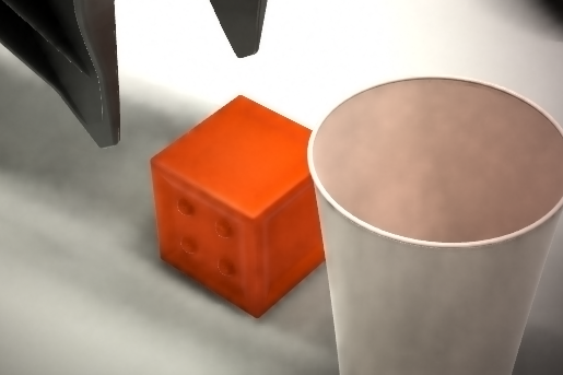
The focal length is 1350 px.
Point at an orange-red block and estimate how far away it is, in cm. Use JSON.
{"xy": [254, 247], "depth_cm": 50.6}
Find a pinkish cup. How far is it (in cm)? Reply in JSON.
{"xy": [398, 153], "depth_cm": 48.6}
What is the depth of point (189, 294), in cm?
54.3
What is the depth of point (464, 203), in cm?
49.4
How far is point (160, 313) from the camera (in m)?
0.536
